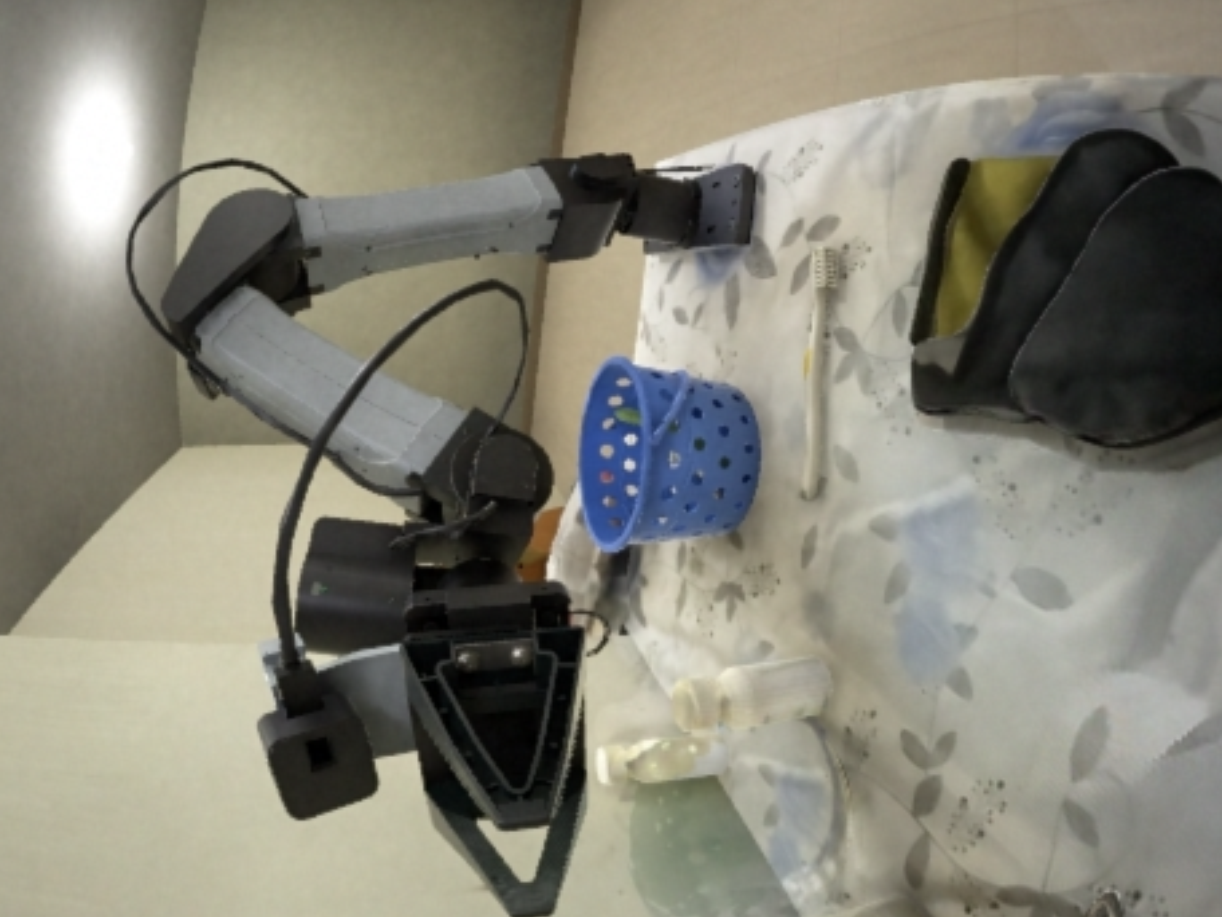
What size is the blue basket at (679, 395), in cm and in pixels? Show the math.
True size ≈ 12.3 cm
Edges: (669, 373), (669, 538)
Size in pixels = 538 − 373 = 165 px
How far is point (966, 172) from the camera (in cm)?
21.2
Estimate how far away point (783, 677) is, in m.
0.344
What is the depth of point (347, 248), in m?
0.362
